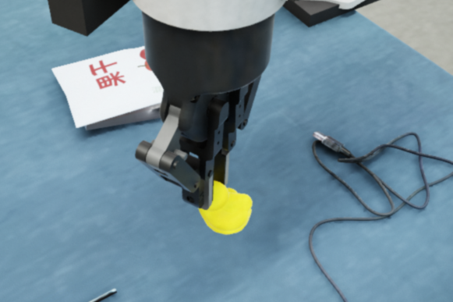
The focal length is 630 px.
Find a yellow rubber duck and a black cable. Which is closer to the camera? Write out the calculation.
Yellow rubber duck: at (224, 216), depth ≈ 46.5 cm
Black cable: at (331, 141), depth ≈ 65.2 cm
Comparison: 46.5 < 65.2
Answer: yellow rubber duck
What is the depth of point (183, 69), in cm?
34.4
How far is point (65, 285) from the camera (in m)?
0.552
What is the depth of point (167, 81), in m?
0.357
